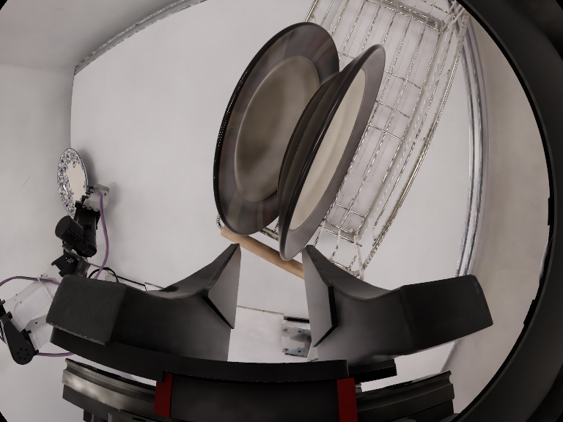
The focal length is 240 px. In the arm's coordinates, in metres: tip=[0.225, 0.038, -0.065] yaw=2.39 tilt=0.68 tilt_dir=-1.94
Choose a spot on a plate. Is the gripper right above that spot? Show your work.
Plate: at (333, 133)
Spot straight below the gripper: (279, 234)
Offset right in the picture ≈ 0.028 m
Offset up in the picture ≈ 0.080 m
Picture right, in the arm's axes = (cos(yaw), sin(yaw)) = (cos(2.39), sin(2.39)) = (-0.731, 0.683)
Picture up, in the arm's axes = (-sin(yaw), cos(yaw)) = (-0.683, -0.731)
Move = offset right × picture right + offset up × picture up = 0.028 × (-0.731, 0.683) + 0.080 × (-0.683, -0.731) = (-0.075, -0.039) m
Goal = tip + move = (0.225, 0.038) + (-0.075, -0.039) = (0.150, -0.001) m
Distance to move = √((-0.075)² + (-0.039)²) = 0.085 m
Lined up (within 0.02 m)? 0.085 ≥ 0.02, so no
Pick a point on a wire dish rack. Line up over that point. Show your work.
Wire dish rack: at (408, 183)
Spot straight below the gripper: (279, 234)
Offset right in the picture ≈ 0.110 m
Offset up in the picture ≈ 0.030 m
Picture right, in the arm's axes = (cos(yaw), sin(yaw)) = (cos(2.39), sin(2.39)) = (-0.731, 0.683)
Picture up, in the arm's axes = (-sin(yaw), cos(yaw)) = (-0.683, -0.731)
Move = offset right × picture right + offset up × picture up = 0.110 × (-0.731, 0.683) + 0.030 × (-0.683, -0.731) = (-0.101, 0.053) m
Goal = tip + move = (0.225, 0.038) + (-0.101, 0.053) = (0.124, 0.091) m
Distance to move = √((-0.101)² + 0.053²) = 0.114 m
Lined up before the move (within 0.02 m)? 0.114 ≥ 0.02, so no
